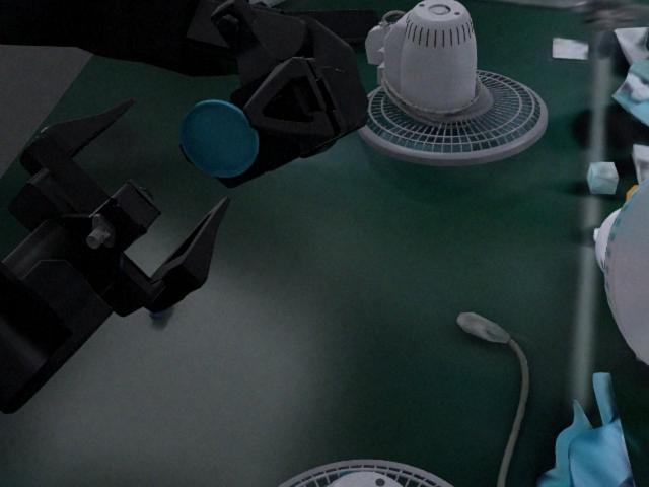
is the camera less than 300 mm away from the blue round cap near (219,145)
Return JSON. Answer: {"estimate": false}
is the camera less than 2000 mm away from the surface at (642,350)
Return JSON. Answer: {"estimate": true}
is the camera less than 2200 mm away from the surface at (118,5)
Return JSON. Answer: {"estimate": true}
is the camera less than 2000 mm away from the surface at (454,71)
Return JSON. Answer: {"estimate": true}
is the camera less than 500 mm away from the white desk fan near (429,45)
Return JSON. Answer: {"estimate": false}
